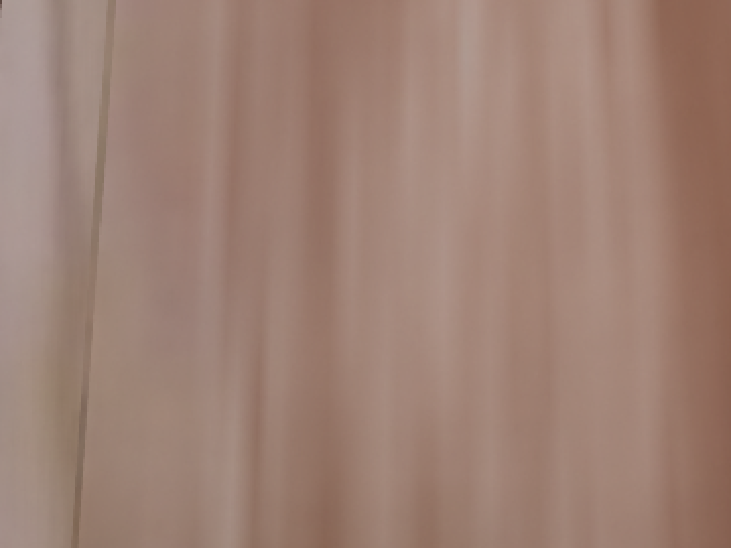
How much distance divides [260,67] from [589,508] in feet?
0.173

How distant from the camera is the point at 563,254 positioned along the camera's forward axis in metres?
0.133

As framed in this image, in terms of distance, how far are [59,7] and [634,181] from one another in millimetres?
86

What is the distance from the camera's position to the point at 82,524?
0.408ft

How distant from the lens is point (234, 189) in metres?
0.135

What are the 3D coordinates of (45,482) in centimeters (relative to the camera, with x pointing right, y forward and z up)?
(-3.8, 16.5, -2.5)

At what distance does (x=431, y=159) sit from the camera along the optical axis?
0.136m

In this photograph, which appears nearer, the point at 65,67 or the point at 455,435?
the point at 455,435

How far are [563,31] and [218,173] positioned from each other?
37mm

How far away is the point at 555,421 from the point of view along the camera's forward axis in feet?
0.420

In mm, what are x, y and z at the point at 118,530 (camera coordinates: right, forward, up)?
(-22, 124, -23)

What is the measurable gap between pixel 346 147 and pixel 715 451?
44 millimetres

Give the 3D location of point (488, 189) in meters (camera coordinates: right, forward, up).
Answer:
(0.012, 0.135, 0.008)

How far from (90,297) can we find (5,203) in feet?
0.102

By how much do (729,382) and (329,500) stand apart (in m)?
0.038

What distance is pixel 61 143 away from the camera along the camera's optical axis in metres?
0.178

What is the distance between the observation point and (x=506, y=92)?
5.45 inches

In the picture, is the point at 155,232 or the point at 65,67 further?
the point at 65,67

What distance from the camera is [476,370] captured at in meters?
0.129

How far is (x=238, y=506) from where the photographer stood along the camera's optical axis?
125 mm

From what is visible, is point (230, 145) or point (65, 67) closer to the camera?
point (230, 145)
